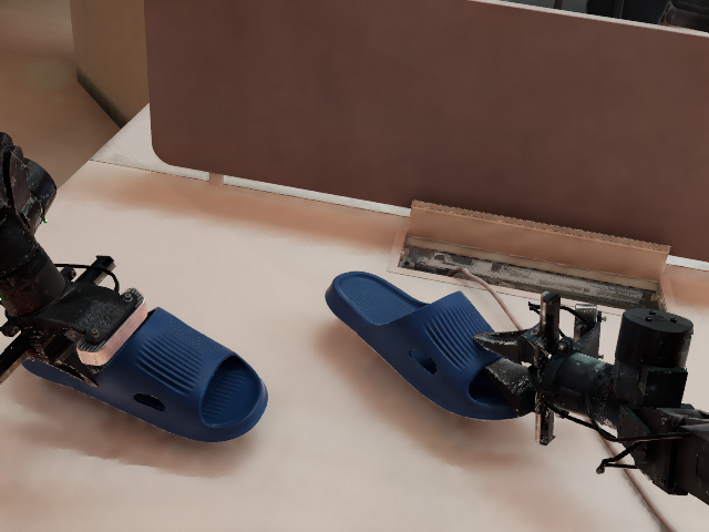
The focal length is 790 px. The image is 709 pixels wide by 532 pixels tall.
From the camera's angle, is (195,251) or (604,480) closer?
(604,480)

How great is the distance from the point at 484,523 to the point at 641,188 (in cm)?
57.4

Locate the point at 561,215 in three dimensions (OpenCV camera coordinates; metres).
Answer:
(0.304, -0.074, 1.157)

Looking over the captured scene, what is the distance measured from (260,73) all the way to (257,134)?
3.79 inches

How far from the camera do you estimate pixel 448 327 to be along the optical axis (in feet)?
2.738

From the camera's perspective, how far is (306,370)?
0.911 metres

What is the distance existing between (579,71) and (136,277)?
25.20 inches

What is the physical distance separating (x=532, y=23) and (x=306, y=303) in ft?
1.516

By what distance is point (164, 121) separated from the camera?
1.191 m

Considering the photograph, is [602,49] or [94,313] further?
[602,49]

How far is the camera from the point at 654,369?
67.3 centimetres

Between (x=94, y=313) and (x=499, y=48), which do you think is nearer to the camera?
(x=94, y=313)

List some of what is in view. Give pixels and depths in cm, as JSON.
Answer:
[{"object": "grey cable", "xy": [639, 484], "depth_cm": 80.8}, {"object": "beige cable box lid", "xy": [490, 231], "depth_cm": 115.2}, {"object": "blue slipper", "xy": [412, 346], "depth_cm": 83.4}]

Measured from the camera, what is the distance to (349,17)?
3.443 feet

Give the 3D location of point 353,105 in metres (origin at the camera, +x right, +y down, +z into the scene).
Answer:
(-0.001, -0.228, 1.120)

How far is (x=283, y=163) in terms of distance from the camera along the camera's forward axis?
1.195m

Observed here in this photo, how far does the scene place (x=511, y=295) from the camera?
3.527ft

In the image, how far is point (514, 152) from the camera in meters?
1.115
